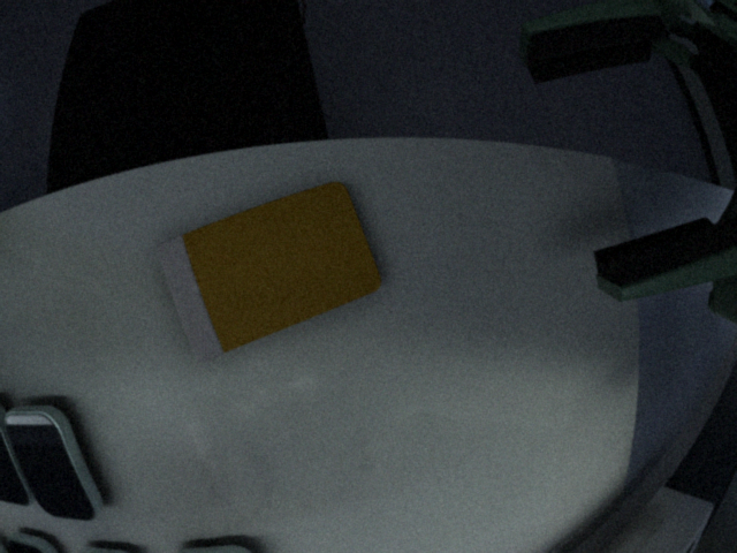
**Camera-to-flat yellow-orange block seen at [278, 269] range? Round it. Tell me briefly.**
Estimated at 10 cm.

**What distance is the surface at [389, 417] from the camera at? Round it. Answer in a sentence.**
It's roughly 11 cm from the lens.

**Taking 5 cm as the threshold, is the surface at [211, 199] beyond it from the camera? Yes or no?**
yes

